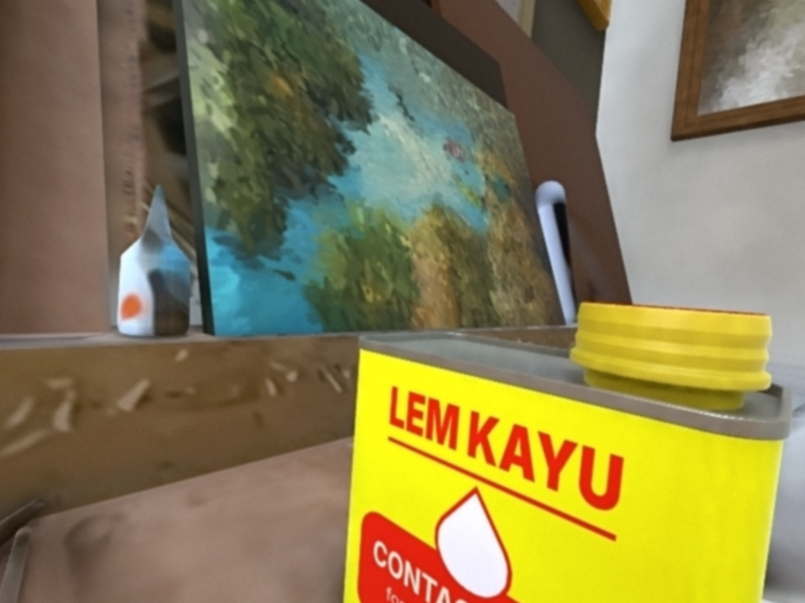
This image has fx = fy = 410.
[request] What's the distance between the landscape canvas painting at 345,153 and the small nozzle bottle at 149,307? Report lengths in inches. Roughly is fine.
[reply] 10in
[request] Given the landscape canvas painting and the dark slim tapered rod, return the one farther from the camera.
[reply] The landscape canvas painting
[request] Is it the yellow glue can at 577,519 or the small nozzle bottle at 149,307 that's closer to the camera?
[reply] The yellow glue can
